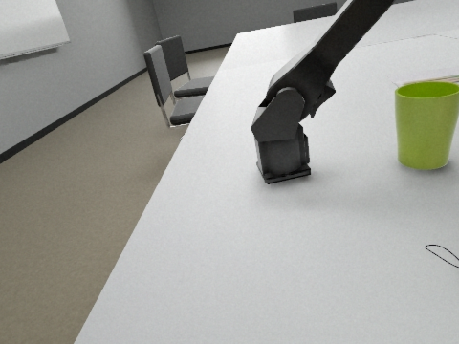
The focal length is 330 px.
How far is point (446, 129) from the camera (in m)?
0.382
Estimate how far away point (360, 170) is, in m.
0.440
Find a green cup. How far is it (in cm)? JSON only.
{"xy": [436, 117], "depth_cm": 37.3}
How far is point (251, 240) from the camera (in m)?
0.350
